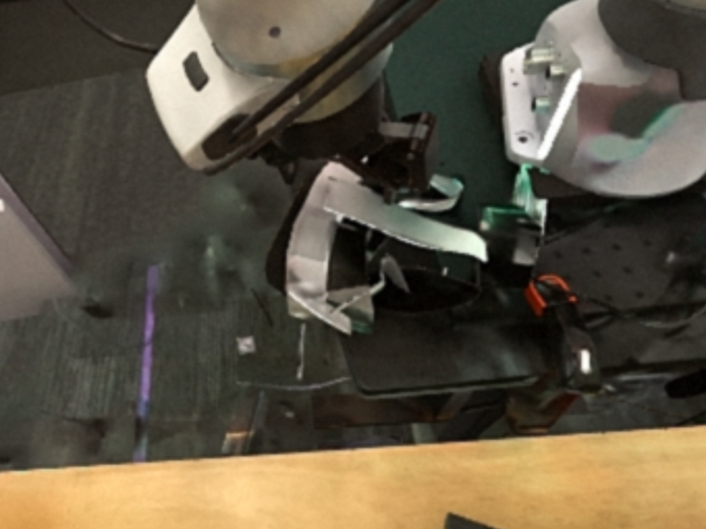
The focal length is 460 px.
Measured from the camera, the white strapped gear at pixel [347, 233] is 0.41 metres away.
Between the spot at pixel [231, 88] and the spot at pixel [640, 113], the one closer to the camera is the spot at pixel [231, 88].
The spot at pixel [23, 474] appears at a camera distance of 0.34 metres.
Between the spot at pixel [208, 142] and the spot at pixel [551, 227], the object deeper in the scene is the spot at pixel [551, 227].
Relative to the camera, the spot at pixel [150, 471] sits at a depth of 0.35 metres.
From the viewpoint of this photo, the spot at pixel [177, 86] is 0.24 metres away.
